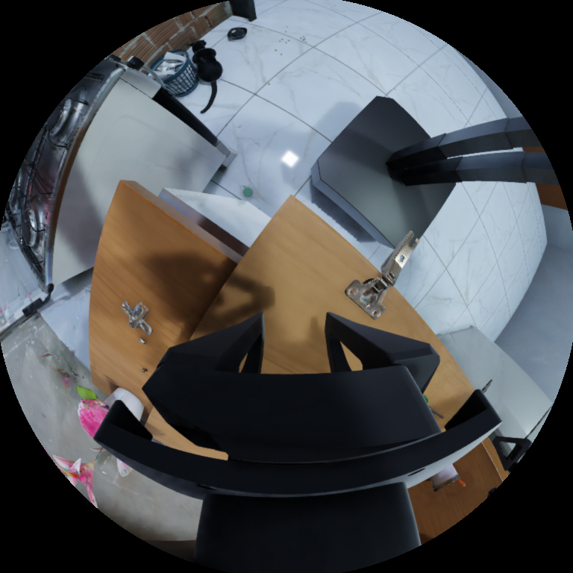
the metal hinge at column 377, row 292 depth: 161 mm
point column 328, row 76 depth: 684 mm
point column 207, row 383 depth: 41 mm
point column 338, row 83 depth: 704 mm
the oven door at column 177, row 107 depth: 303 mm
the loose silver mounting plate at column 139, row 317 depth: 177 mm
